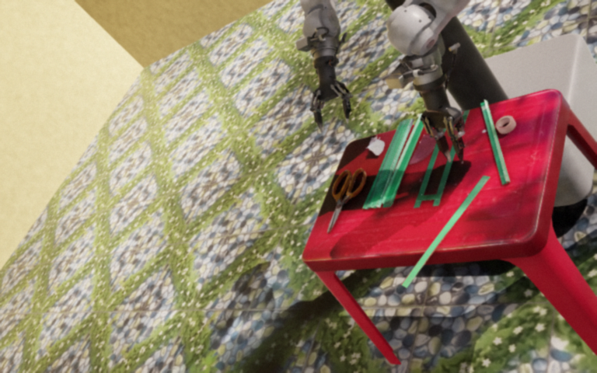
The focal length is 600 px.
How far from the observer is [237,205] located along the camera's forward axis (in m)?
3.01

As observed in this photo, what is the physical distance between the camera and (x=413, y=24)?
114.8 cm

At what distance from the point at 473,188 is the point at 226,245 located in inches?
66.79

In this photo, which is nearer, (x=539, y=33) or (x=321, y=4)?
(x=321, y=4)

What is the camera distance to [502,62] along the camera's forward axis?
193.3cm

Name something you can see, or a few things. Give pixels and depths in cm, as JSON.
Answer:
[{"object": "light green strip", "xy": [410, 278], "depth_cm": 125.7}, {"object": "long green strip", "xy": [404, 162], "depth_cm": 152.3}, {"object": "scissors", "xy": [339, 203], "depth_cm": 158.0}]

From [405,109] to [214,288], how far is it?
1151 millimetres

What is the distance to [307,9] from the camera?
5.616 ft

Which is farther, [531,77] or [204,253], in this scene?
[204,253]

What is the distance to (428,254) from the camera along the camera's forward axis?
126.8cm

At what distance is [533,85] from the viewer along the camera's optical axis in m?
1.77

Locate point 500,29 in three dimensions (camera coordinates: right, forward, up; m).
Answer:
(0.856, 2.546, 0.665)

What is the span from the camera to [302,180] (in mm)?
2769

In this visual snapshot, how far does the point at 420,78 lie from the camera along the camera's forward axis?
1207 millimetres

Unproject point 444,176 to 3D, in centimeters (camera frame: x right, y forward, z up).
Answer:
(33.9, 139.6, 2.4)

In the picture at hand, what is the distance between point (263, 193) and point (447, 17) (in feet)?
6.11

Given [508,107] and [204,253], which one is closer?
[508,107]

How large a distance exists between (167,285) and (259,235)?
0.58 metres
